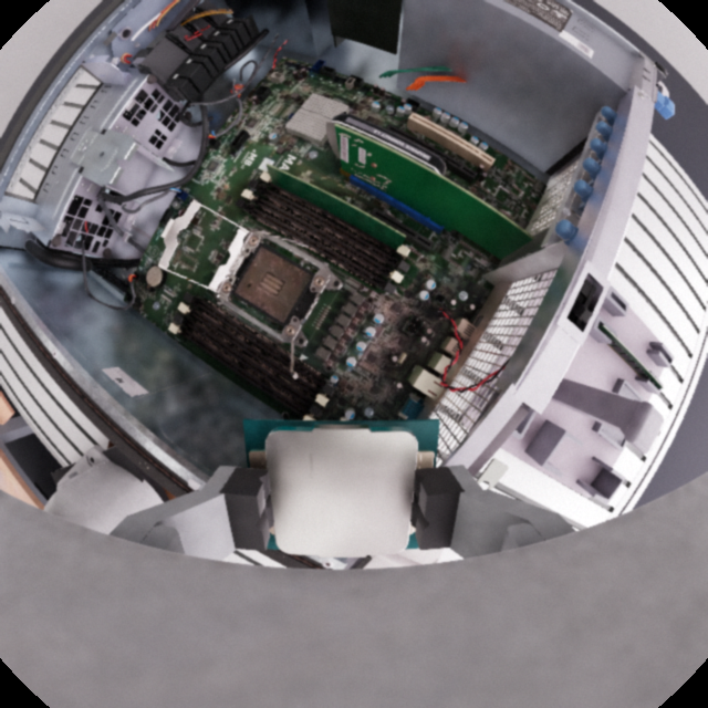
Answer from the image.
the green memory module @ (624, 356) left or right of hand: right
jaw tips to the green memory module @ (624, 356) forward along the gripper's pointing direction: 17 cm
